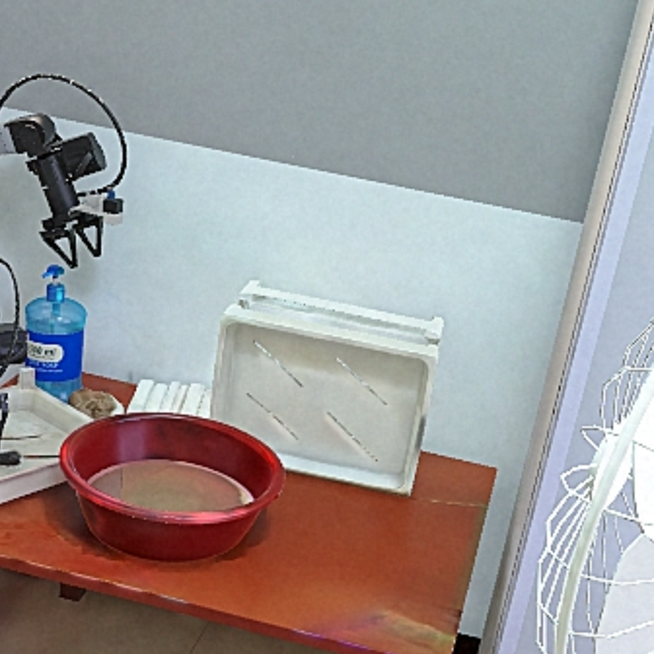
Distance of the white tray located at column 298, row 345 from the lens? Its depth is about 2.16 meters.
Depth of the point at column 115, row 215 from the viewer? Its depth is about 2.22 meters.
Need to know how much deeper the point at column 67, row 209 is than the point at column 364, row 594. The point at column 67, row 209 sits 0.38 meters further back.
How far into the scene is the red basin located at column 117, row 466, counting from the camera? It's 2.05 meters away.
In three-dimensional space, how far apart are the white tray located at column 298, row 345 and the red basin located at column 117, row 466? About 0.40 meters apart.
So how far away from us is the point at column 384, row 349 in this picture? The point at column 384, row 349 sits about 2.09 meters away.
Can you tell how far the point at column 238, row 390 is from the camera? Depth: 2.21 meters.
